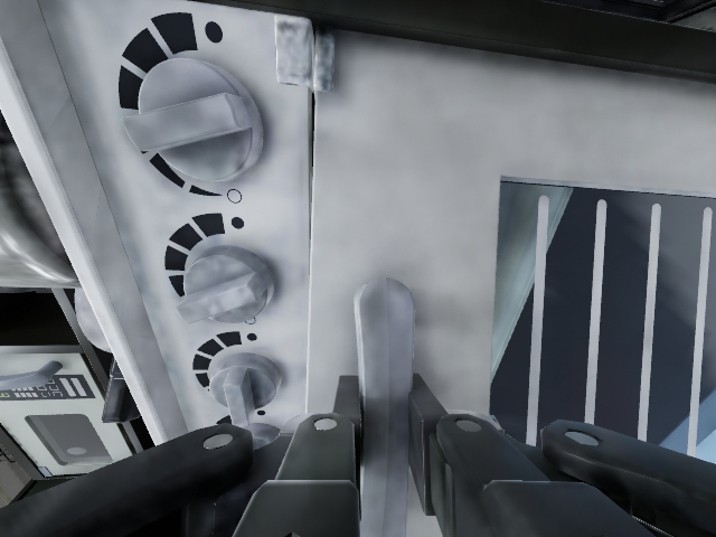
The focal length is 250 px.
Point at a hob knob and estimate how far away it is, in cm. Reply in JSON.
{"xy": [185, 132], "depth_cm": 8.5}
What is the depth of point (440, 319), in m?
0.107
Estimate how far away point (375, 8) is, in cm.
8.9
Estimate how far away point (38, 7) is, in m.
0.084
